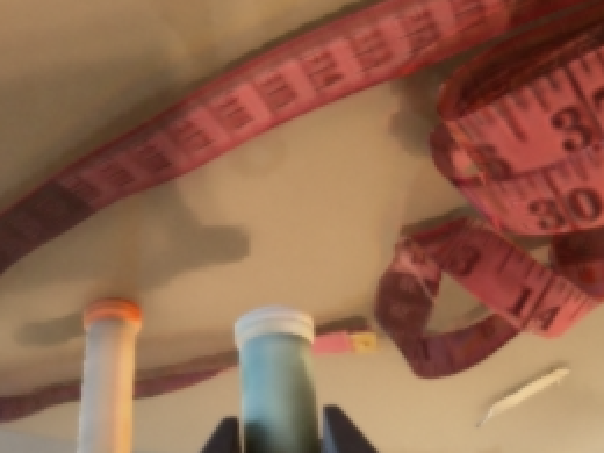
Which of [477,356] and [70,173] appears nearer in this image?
[70,173]

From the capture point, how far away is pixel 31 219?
0.403 feet

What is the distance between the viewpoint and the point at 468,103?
10.9 centimetres

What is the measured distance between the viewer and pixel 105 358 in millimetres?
144

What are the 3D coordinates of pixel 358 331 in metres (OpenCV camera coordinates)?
(0.019, 0.034, 0.179)

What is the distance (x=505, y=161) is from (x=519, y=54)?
0.084ft

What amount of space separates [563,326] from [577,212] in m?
0.047

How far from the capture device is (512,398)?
25.7 cm

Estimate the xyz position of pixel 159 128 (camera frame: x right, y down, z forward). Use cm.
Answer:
(-2.8, -2.0, 10.8)

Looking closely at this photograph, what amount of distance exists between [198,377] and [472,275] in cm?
10.7

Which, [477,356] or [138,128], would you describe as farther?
[477,356]

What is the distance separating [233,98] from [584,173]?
6.7 cm

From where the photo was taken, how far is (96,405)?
13.5 cm

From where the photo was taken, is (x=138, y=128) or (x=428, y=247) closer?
(x=138, y=128)

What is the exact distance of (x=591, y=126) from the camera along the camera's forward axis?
8.6 centimetres

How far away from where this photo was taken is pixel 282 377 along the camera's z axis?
0.109 m

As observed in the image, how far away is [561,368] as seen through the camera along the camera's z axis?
0.772 ft
